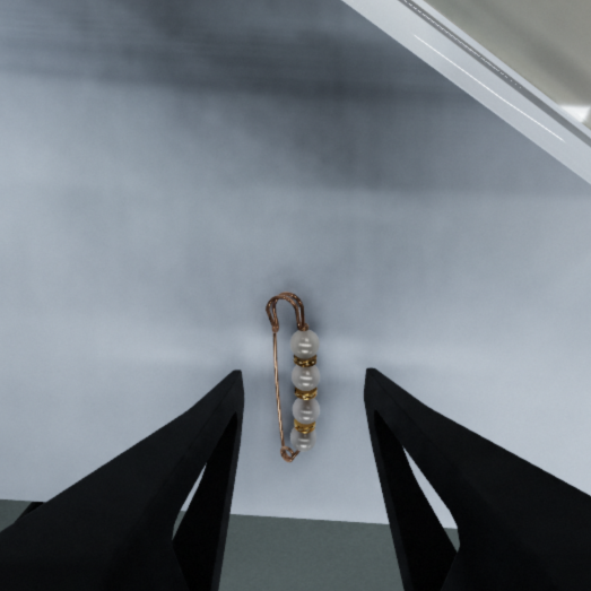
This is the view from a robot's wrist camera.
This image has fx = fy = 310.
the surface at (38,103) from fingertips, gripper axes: 0.084m to the left; 0.090m up; 0.025m forward
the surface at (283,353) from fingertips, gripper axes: 0.008m to the left; 0.004m up; 0.013m forward
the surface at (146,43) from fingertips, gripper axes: 0.048m to the left; 0.105m up; 0.027m forward
